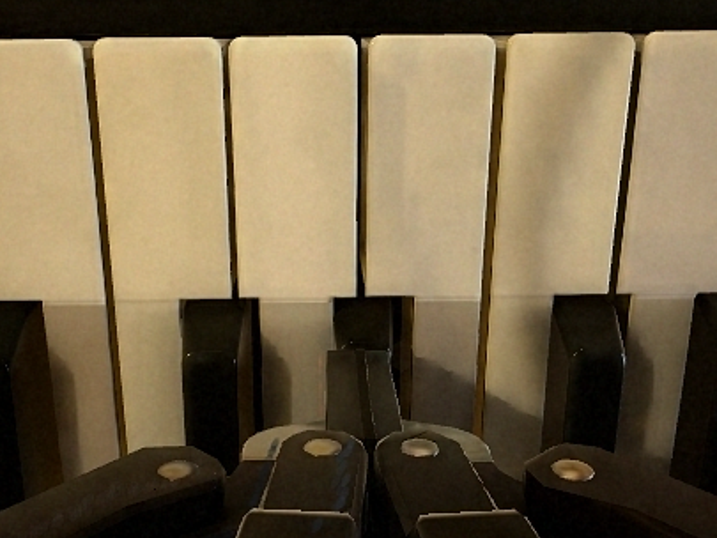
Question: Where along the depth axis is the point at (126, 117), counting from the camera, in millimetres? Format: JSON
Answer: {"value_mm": 143}

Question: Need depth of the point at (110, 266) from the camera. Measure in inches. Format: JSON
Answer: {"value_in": 6.3}

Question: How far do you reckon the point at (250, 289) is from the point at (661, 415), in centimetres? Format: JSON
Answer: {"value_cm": 8.5}

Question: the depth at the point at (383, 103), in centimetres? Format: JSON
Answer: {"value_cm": 14.5}

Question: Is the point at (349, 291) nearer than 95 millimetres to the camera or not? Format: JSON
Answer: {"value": false}

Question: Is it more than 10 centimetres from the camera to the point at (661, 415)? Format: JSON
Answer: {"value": true}

